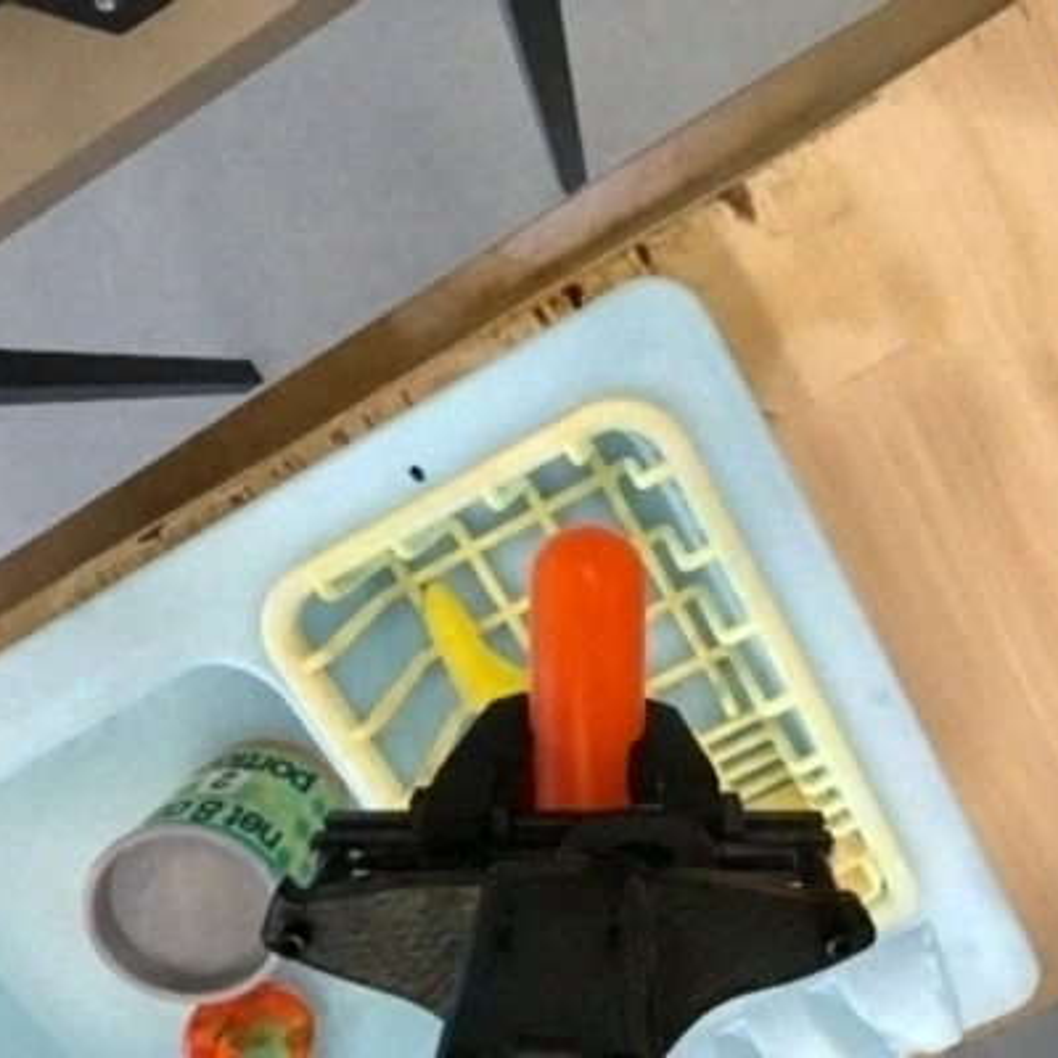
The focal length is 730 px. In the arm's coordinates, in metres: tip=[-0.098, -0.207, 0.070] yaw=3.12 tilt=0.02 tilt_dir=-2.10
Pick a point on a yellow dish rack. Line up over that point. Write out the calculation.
Yellow dish rack: pixel (286, 617)
Where the gripper would land: (596, 634)
Offset right in the image ~ -0.083 m
Offset up in the image ~ 0.024 m
Image right, in the arm's axes = (cos(yaw), sin(yaw)) = (cos(3.12), sin(3.12)) = (-1.000, 0.022)
Image up, in the arm's axes = (-sin(yaw), cos(yaw)) = (-0.022, -1.000)
Move = offset right * image right + offset up * image up = -0.083 * (-1.000, 0.022) + 0.024 * (-0.022, -1.000) = (0.082, -0.026) m
Target = tip + move = (-0.098, -0.207) + (0.082, -0.026) = (-0.016, -0.233) m
Length of the move = sqrt(0.082**2 + (-0.026)**2) = 0.086 m
Lined up before moving (within 0.02 m)? 0.086 >= 0.02, so no
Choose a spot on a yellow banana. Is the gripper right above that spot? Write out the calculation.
Yellow banana: pixel (493, 678)
Where the gripper would land: (596, 634)
Offset right in the image ~ -0.032 m
Offset up in the image ~ -0.006 m
Image right, in the arm's axes = (cos(yaw), sin(yaw)) = (cos(3.12), sin(3.12)) = (-1.000, 0.022)
Image up, in the arm's axes = (-sin(yaw), cos(yaw)) = (-0.022, -1.000)
Move = offset right * image right + offset up * image up = -0.032 * (-1.000, 0.022) + (-0.006) * (-0.022, -1.000) = (0.032, 0.005) m
Target = tip + move = (-0.098, -0.207) + (0.032, 0.005) = (-0.066, -0.202) m
Length of the move = sqrt(0.032**2 + 0.005**2) = 0.032 m
Lined up (within 0.02 m)? 0.032 >= 0.02, so no
